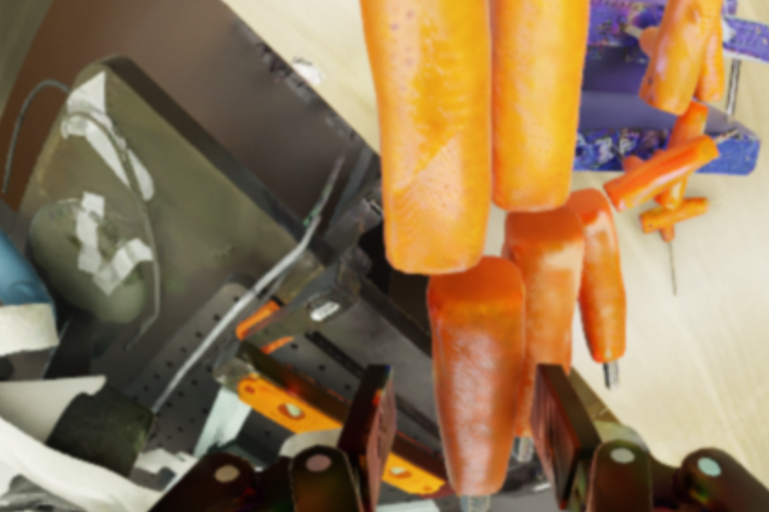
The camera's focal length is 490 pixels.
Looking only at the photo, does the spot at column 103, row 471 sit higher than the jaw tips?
no
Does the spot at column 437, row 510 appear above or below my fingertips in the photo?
below
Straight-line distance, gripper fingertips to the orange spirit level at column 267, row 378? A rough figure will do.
20 centimetres
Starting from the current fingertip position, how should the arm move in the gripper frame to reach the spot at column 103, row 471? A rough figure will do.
left by 19 centimetres, down by 9 centimetres, forward by 4 centimetres
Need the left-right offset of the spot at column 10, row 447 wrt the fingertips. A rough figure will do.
left by 22 centimetres
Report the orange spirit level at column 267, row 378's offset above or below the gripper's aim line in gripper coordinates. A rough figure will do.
down by 8 centimetres
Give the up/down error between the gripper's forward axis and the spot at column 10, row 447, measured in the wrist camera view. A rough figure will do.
down by 6 centimetres
